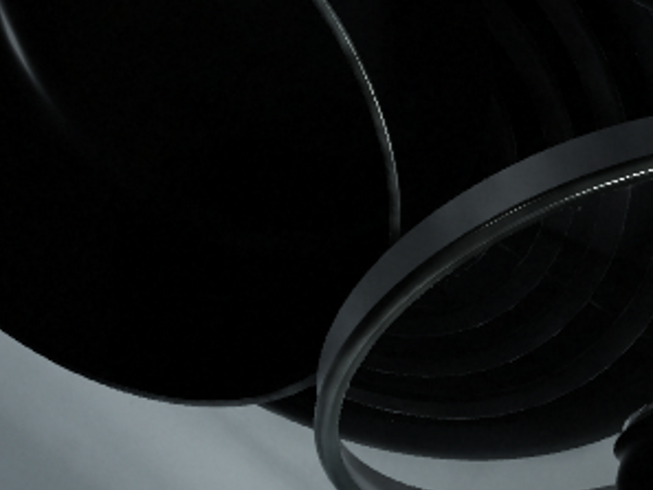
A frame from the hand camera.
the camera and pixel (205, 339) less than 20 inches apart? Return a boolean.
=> True
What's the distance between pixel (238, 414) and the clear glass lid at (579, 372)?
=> 7.8 inches
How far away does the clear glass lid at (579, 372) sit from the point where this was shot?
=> 9.3 inches
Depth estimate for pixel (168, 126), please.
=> 13.0 inches
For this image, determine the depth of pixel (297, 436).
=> 16.0 inches
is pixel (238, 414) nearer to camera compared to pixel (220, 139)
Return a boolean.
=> False
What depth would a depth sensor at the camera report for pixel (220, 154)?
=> 12.9 inches
